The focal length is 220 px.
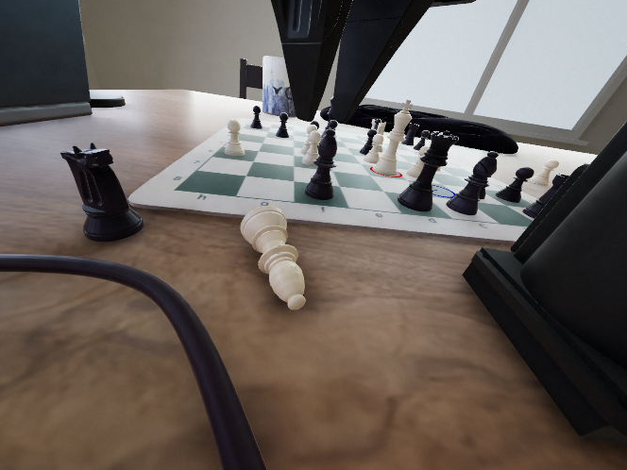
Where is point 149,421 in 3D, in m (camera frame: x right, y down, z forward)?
(-0.039, 0.043, 0.051)

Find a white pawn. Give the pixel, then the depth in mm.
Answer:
(232, 126), 199 mm

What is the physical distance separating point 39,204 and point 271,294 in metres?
0.135

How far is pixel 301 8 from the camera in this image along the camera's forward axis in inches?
3.63

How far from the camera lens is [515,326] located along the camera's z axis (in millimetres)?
86

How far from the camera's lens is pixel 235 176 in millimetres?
171

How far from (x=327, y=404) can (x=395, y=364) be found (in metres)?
0.026

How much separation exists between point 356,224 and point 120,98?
456mm

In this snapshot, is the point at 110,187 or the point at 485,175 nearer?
the point at 110,187

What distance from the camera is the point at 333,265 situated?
0.107 metres

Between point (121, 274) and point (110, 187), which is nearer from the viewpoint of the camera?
point (121, 274)

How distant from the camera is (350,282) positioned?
0.327 feet

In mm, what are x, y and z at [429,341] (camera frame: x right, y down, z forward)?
(41, 38, 83)

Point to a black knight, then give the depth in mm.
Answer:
[116,209], 91 mm

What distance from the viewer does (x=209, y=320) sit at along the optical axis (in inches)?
2.88

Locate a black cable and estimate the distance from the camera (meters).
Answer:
(235, 458), 0.025 meters

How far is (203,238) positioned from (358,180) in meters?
0.147

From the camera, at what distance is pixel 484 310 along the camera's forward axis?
0.329 ft

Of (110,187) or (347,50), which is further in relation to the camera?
(347,50)

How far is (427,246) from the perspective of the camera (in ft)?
0.445
